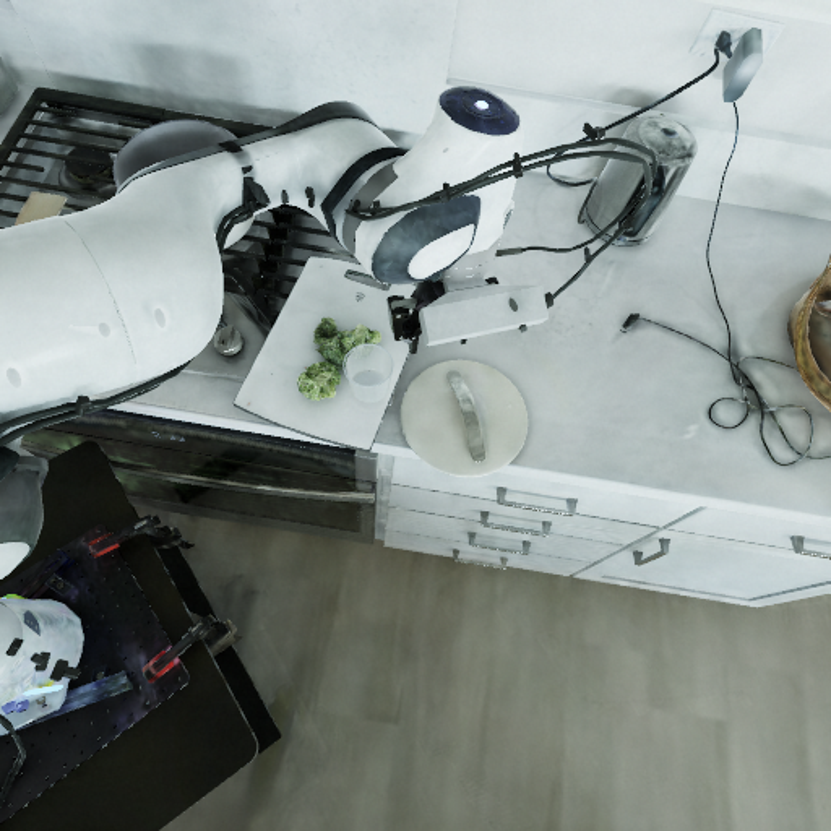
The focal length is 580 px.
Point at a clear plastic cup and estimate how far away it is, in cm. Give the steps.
Pixel: (370, 388)
Edges: (369, 344), (369, 402)
Size in pixels = 402 - 344 = 58 px
True size: about 8.3 cm
Depth = focal length * true size / size in pixels = 580 * 8.3 / 58 = 83.0 cm
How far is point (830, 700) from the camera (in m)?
1.686
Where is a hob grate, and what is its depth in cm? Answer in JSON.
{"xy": [17, 133], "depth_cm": 104.1}
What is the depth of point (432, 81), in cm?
102.7
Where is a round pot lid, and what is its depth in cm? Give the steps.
Pixel: (461, 432)
Edges: (401, 418), (527, 418)
Size in pixels = 527 - 401 = 126 px
True size: about 19.9 cm
Depth = focal length * true size / size in pixels = 580 * 19.9 / 126 = 91.6 cm
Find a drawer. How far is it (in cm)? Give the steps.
Pixel: (443, 549)
Edges: (384, 539), (577, 570)
Size in pixels = sqrt((577 - 384)^2 + (570 - 539)^2) = 195 px
True size: about 52.9 cm
Depth = focal length * true size / size in pixels = 580 * 52.9 / 195 = 157.3 cm
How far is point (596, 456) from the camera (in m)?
0.918
